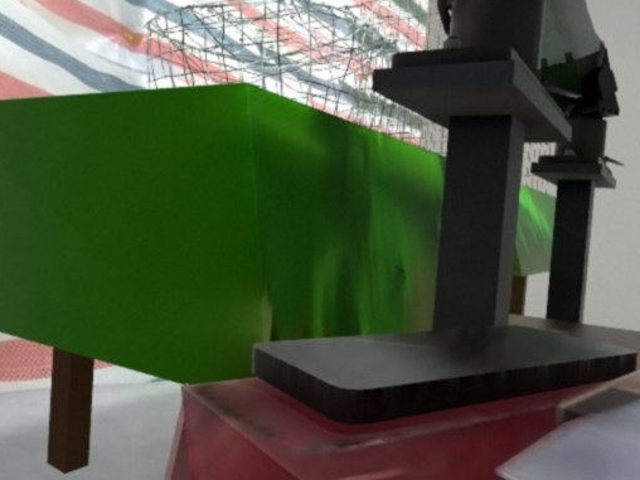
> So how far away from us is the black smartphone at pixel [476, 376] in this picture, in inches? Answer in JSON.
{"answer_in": 7.6}
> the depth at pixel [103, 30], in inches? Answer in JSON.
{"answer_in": 52.4}
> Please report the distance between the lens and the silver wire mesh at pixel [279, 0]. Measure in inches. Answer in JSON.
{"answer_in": 25.3}
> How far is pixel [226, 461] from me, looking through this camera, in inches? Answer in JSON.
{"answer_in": 5.8}
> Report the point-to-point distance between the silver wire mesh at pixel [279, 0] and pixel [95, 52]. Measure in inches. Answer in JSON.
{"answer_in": 31.6}
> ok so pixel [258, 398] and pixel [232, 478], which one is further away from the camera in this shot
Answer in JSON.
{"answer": "pixel [258, 398]"}
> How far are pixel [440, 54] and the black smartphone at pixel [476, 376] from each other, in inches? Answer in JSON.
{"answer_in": 8.0}
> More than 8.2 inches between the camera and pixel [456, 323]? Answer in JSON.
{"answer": true}
